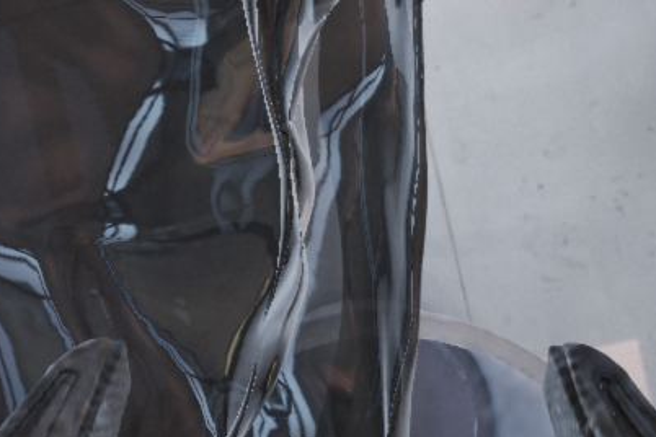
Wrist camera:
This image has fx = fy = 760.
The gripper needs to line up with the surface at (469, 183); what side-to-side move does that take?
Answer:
Looks like 93 millimeters to the right.
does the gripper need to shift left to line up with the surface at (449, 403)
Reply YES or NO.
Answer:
NO
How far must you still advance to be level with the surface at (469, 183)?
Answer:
Something like 396 millimeters.
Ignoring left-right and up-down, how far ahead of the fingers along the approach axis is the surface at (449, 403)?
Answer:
About 311 millimeters.
